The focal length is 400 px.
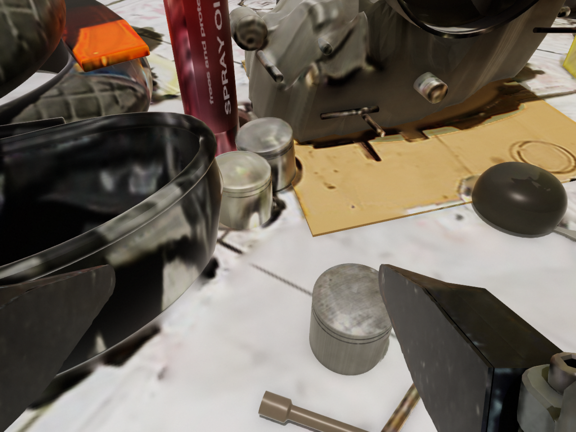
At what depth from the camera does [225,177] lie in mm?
342

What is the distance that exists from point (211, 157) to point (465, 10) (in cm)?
30.8

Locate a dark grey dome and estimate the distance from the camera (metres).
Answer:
(526, 209), 0.345 metres

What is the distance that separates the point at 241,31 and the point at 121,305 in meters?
0.314

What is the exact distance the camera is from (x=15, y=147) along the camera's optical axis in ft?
0.906

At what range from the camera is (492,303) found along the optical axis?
6.9cm

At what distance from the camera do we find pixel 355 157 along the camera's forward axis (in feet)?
1.443

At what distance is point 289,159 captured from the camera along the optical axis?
1.287ft

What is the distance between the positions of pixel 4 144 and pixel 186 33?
16.7 centimetres

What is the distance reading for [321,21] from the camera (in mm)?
379

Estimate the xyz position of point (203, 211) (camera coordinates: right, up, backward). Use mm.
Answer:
(-58, 3, -274)

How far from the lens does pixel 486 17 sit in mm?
386

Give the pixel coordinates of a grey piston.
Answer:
(344, 341)

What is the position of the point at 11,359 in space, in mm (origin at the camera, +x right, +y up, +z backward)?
(-47, -25, -69)

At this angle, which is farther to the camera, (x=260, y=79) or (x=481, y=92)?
(x=481, y=92)

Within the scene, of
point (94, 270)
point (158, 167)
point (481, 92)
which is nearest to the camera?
point (94, 270)

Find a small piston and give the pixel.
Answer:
(258,138)

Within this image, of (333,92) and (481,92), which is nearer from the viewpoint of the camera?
(333,92)

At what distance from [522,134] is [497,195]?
0.166 meters

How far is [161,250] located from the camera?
0.251m
